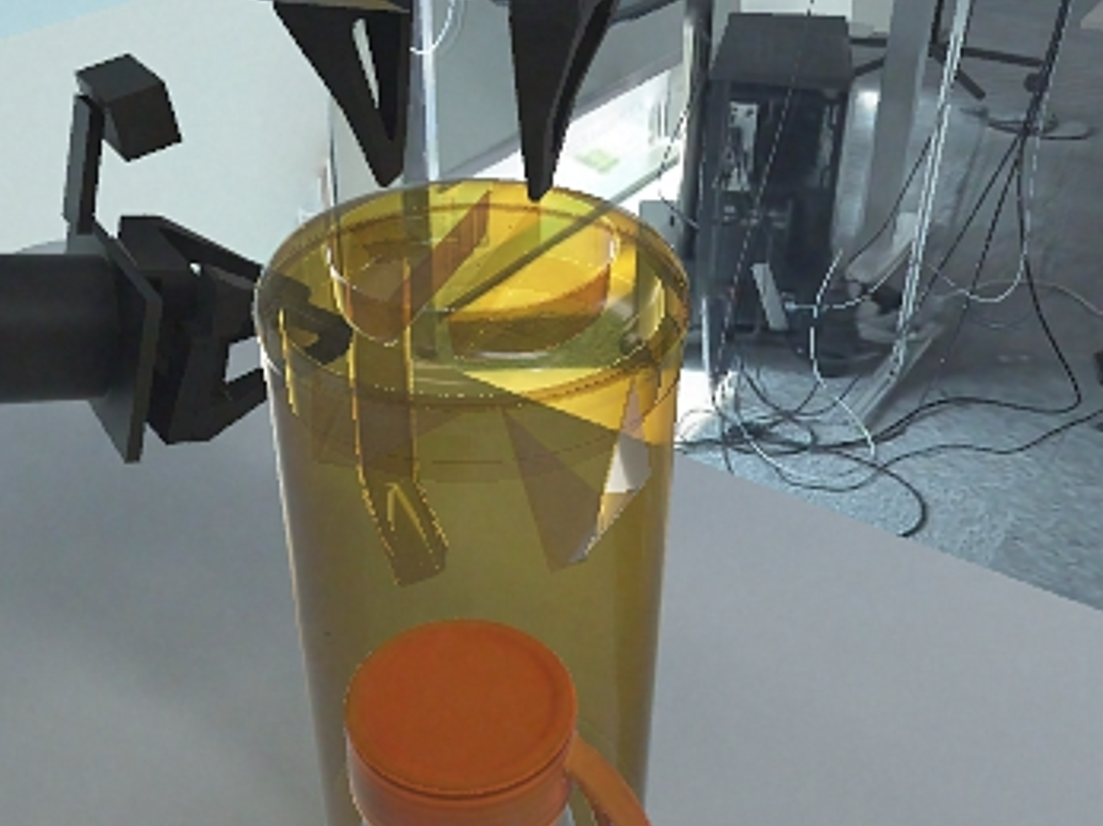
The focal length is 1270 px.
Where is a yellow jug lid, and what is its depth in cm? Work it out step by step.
Position in the image: (497, 268)
Edge pixels: (277, 358), (660, 235)
Apparent size = √((660 - 277)² + (358 - 235)²) = 402 px
Physical size ≈ 13.8 cm
Distance from the camera = focal length × physical size / apparent size = 1270 × 13.8 / 402 = 43.6 cm
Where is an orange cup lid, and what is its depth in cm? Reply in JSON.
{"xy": [491, 760], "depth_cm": 35.5}
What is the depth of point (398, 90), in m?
0.43
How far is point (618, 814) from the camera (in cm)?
36.3
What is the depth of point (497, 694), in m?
0.38
